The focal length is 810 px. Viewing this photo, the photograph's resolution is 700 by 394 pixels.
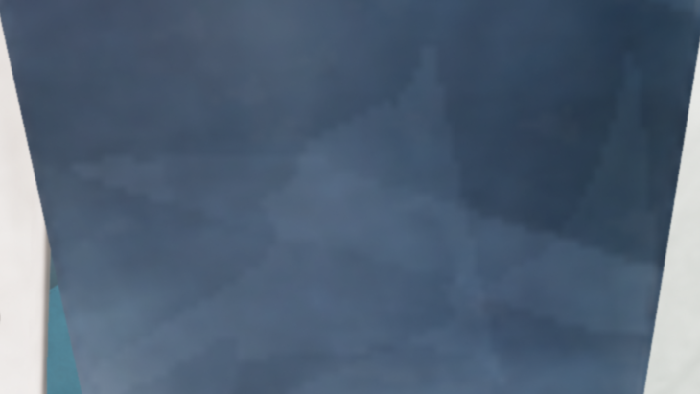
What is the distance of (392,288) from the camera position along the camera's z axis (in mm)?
84

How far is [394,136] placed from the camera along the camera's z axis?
7.7 centimetres

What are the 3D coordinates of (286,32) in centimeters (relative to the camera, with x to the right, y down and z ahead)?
(-0.6, -1.5, 7.2)

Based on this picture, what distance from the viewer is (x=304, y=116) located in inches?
2.98

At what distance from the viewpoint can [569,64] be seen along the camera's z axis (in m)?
0.074

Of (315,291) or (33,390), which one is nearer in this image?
(315,291)

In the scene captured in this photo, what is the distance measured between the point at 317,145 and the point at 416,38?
0.014 m

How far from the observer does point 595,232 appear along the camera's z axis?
8.1cm

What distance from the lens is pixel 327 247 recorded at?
0.082 meters

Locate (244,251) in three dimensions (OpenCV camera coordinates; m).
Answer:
(-0.011, 0.006, 0.082)

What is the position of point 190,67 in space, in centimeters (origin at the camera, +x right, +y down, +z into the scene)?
(-1.5, -1.2, 7.4)

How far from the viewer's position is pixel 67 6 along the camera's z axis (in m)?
0.071

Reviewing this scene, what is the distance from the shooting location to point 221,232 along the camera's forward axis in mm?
81

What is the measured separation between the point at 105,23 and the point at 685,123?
2.14 inches

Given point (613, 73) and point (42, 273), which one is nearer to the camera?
point (613, 73)

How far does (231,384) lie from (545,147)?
0.042 metres

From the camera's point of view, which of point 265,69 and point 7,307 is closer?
point 265,69

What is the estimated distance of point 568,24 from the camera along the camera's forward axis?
72 mm

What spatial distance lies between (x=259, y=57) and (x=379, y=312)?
3.0 centimetres

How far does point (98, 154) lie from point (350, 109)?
25 millimetres
